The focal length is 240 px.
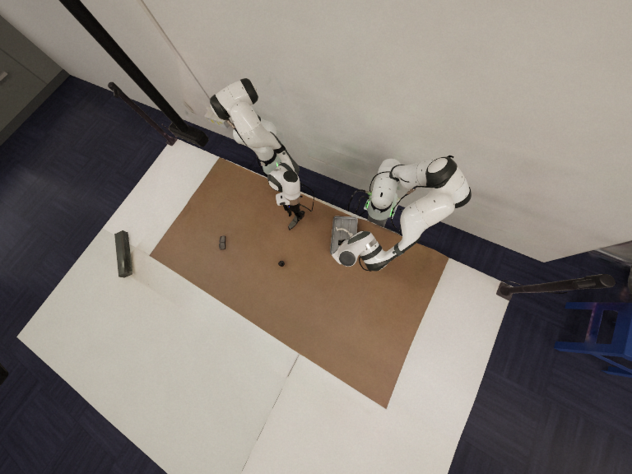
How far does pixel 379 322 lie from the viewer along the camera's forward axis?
1.202 meters

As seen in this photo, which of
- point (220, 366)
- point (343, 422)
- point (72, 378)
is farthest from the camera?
point (72, 378)

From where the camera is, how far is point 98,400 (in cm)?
127.8

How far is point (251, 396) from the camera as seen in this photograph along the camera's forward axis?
3.874 feet

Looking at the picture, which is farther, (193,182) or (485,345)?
(193,182)

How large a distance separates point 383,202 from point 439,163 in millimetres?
323

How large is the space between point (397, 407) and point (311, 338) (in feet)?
1.625

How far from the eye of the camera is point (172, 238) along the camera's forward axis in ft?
5.026

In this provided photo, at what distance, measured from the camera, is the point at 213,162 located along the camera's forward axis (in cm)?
168.3

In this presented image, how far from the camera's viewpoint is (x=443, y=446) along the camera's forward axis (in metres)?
1.028

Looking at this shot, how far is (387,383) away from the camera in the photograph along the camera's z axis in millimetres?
1124

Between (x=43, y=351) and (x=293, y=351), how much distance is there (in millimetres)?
1531

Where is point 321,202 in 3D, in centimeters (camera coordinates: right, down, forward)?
(3.3, -21.7, 146.5)

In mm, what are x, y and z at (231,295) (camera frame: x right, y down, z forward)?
(-484, 333, 1357)

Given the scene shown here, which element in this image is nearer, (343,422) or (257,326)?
(343,422)

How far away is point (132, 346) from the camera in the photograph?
1344 millimetres

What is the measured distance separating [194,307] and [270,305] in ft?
1.486
